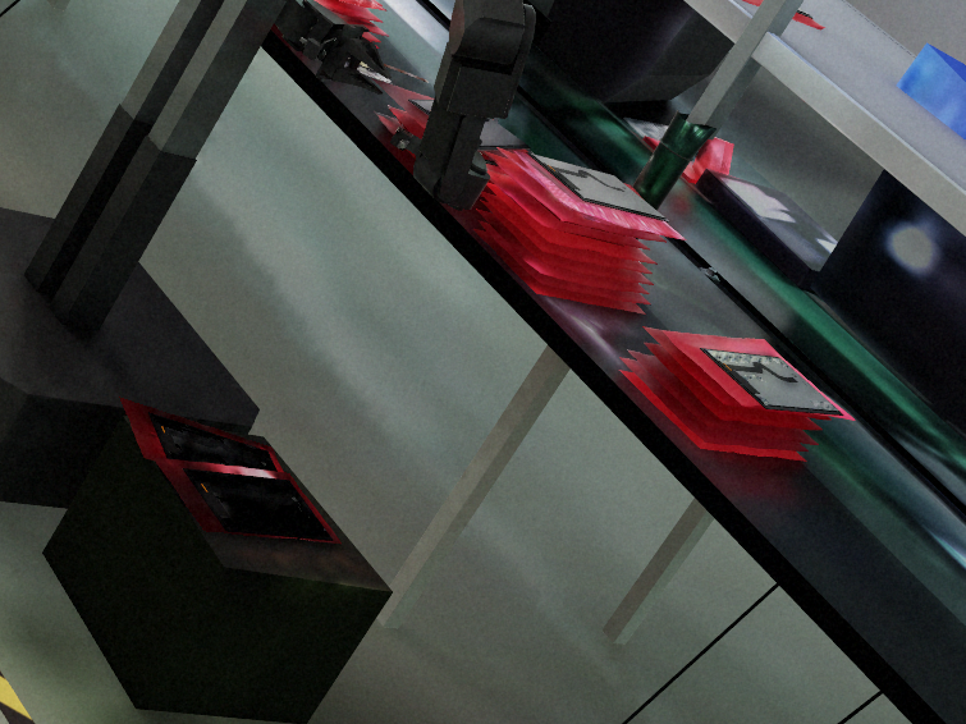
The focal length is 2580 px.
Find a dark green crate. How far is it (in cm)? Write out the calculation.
Pixel: (204, 621)
Endpoints: (78, 492), (344, 667)
Apparent size = √((344 - 78)² + (667 - 492)²) = 318 px
Actual size ≈ 50.3 cm
Distance from the camera = focal length × actual size / apparent size = 2580 × 50.3 / 318 = 408.1 cm
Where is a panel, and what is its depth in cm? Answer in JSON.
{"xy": [237, 508], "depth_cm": 395.1}
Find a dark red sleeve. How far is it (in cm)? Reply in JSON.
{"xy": [181, 477], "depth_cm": 394.3}
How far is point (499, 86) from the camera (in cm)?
374.2
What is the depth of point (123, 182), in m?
4.219
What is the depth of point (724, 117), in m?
4.178
